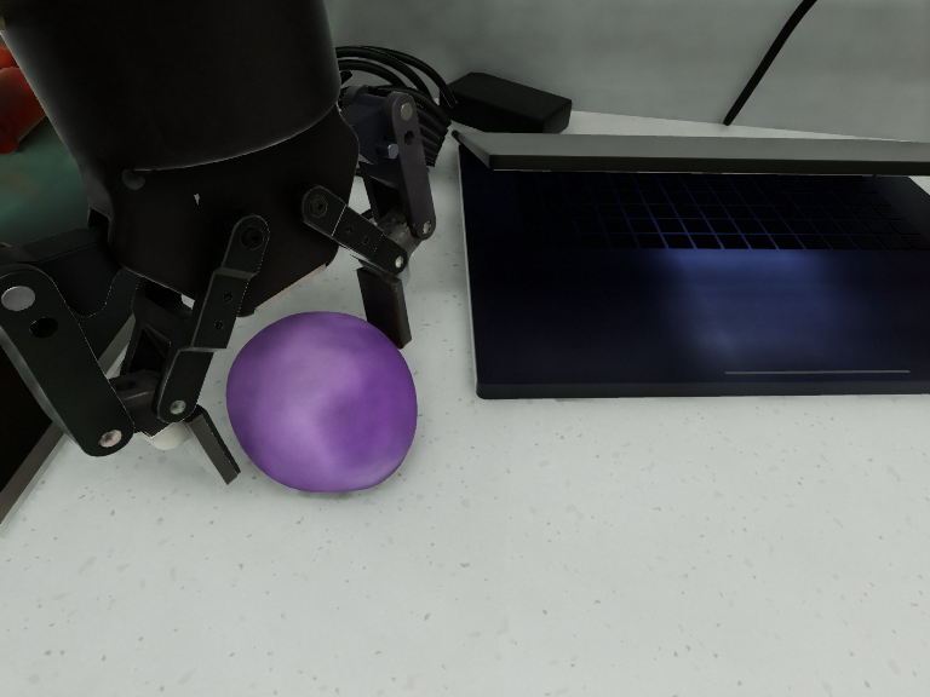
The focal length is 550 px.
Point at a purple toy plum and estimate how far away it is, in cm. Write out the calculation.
Pixel: (340, 426)
Edge pixels: (226, 401), (416, 401)
Size in the image = 416 - 226 = 190 px
Real size ≈ 7.6 cm
Depth = focal length · real size / size in the image = 550 · 7.6 / 190 = 22.0 cm
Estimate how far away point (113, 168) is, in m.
0.130
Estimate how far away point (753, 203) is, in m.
0.403
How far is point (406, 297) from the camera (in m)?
0.337
